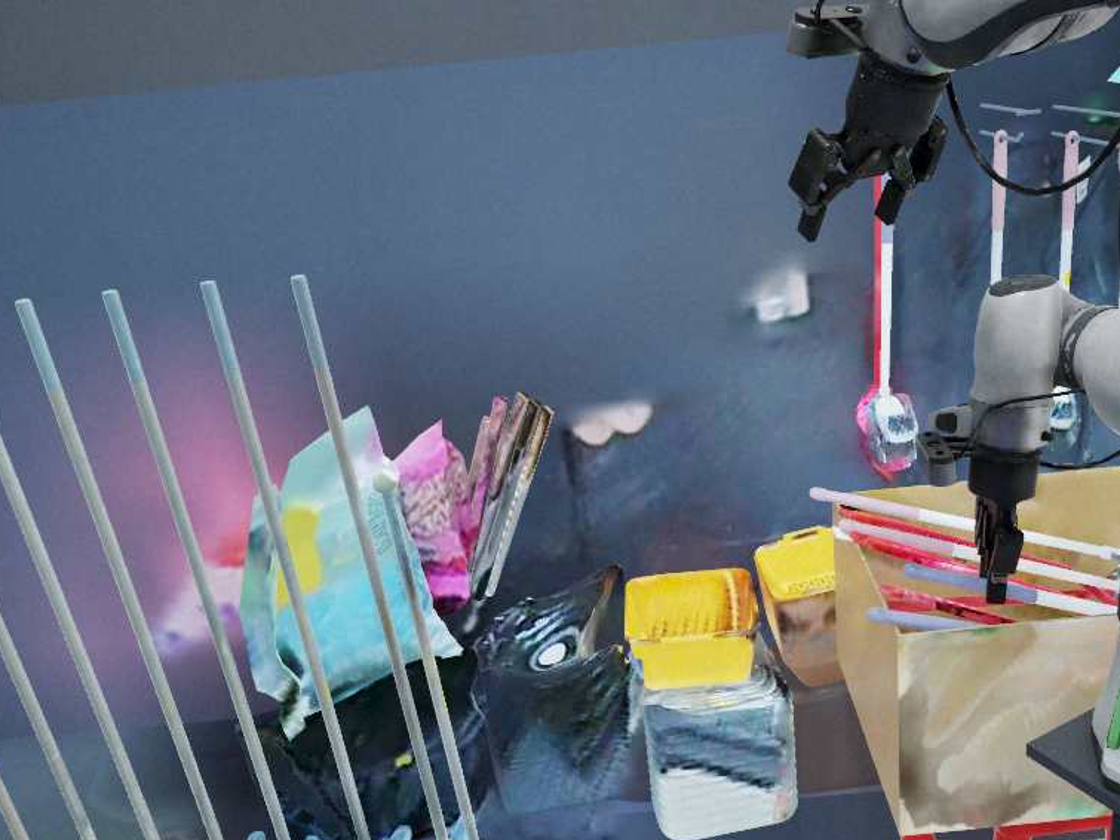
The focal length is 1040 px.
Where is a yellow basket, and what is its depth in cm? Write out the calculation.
Pixel: (709, 637)
Edges: (624, 635), (761, 622)
Span in pixels = √((761 − 624)² + (635 − 622)²) = 138 px
Real span ≈ 21.7 cm
Depth = focal length × real span / span in pixels = 1040 × 21.7 / 138 = 163.5 cm
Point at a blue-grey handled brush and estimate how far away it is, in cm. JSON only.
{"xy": [1056, 601], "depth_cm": 120.1}
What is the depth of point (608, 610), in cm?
186.6
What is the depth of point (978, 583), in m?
1.203
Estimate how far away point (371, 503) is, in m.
1.580
